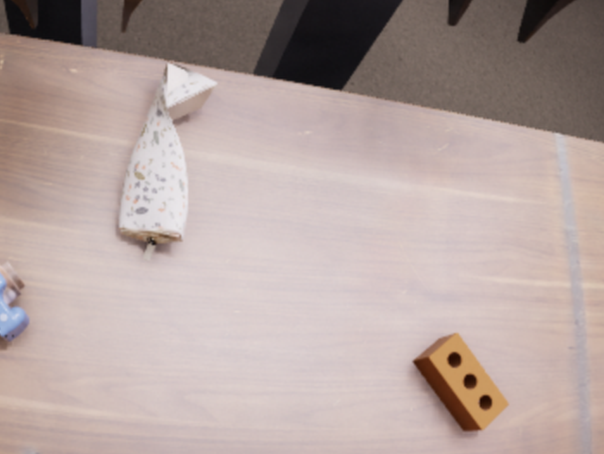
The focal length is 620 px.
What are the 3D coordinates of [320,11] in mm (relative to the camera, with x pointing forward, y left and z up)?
(949, -28, 342)

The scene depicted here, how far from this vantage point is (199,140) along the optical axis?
66.6 centimetres

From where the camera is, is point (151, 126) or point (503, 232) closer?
point (151, 126)

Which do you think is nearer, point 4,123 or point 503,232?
point 4,123

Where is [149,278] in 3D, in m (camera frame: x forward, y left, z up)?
(0.607, 0.151, -0.053)

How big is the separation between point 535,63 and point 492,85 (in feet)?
0.817

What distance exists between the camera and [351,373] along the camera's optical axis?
0.635 metres

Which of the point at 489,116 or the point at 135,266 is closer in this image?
the point at 135,266

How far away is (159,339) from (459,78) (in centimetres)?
159.5

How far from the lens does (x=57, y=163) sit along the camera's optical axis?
613mm

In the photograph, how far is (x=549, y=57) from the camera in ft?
6.845

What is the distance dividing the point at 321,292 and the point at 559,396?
0.322m

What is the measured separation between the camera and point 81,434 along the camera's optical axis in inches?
21.40

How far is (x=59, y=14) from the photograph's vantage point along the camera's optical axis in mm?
959

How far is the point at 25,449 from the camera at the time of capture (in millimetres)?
523

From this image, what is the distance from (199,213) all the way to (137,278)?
9.5 cm

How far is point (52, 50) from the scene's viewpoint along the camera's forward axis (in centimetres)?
64.7

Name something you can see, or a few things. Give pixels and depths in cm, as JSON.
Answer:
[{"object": "white patterned pen bag", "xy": [159, 149], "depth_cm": 60.8}]
